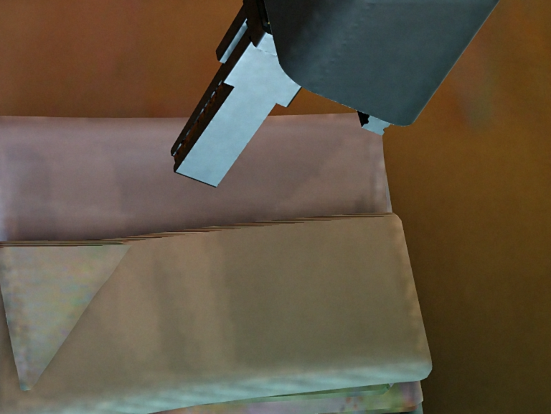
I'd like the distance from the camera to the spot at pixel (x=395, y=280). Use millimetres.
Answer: approx. 856 millimetres
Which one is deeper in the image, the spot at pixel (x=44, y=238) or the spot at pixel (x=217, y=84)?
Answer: the spot at pixel (x=44, y=238)
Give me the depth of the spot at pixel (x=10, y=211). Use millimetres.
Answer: approx. 869 millimetres
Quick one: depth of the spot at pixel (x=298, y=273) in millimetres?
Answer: approx. 854 millimetres
